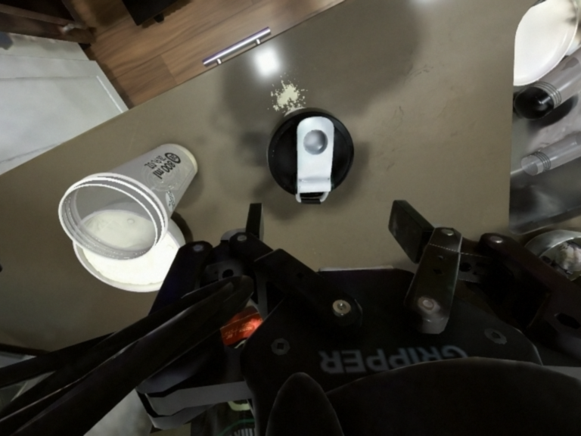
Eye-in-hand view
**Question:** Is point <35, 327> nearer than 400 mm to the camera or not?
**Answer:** No.

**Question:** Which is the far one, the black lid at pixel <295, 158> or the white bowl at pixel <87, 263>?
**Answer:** The white bowl.

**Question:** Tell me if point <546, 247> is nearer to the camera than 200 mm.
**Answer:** No.

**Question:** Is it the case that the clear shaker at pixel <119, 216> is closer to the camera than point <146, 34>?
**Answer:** Yes.

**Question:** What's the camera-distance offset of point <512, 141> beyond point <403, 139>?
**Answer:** Roughly 209 mm.

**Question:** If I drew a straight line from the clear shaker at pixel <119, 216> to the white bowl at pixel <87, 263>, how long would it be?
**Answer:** Roughly 179 mm.

